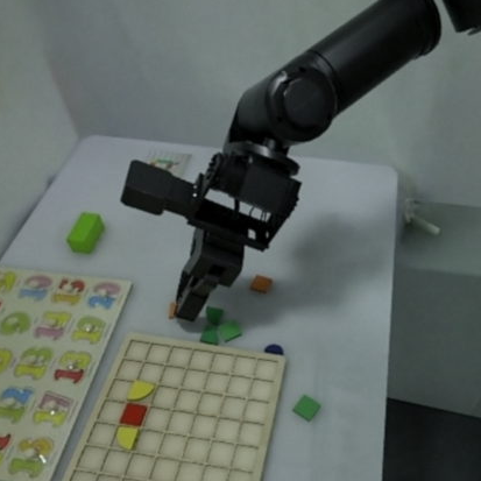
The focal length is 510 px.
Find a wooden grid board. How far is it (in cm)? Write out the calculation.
Position in the image: (197, 415)
Endpoints: (90, 416), (267, 446)
Apparent size = √((267 - 90)² + (446 - 416)²) = 180 px
Physical size ≈ 22.5 cm
Distance from the camera = focal length · physical size / apparent size = 510 · 22.5 / 180 = 63.8 cm
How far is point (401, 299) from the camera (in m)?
0.951
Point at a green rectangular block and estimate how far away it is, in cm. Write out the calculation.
Position in the image: (93, 230)
Endpoints: (74, 252), (96, 213)
Apparent size = √((96 - 74)² + (252 - 213)²) = 45 px
Physical size ≈ 7.2 cm
Distance from the camera = focal length · physical size / apparent size = 510 · 7.2 / 45 = 81.6 cm
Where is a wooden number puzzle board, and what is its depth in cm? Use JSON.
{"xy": [33, 342], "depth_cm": 68.1}
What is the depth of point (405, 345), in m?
1.072
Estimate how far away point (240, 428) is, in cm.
62.5
